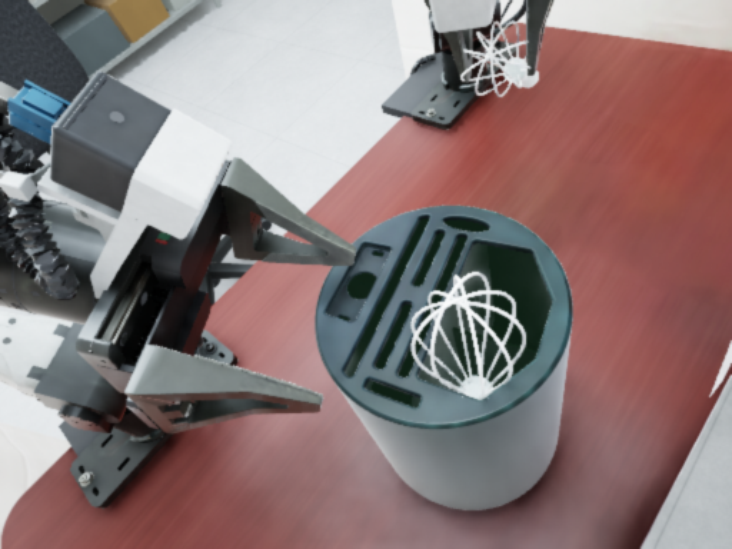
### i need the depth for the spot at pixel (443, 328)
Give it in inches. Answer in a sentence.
I'd estimate 10.8 in.

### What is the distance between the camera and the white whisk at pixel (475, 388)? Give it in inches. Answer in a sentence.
The white whisk at pixel (475, 388) sits about 11.3 in away.

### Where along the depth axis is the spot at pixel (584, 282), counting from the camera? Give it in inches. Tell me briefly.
Roughly 18.9 in.

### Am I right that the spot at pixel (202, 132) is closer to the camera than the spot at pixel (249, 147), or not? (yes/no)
yes

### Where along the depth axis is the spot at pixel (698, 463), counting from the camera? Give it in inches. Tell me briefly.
About 38.7 in from the camera.

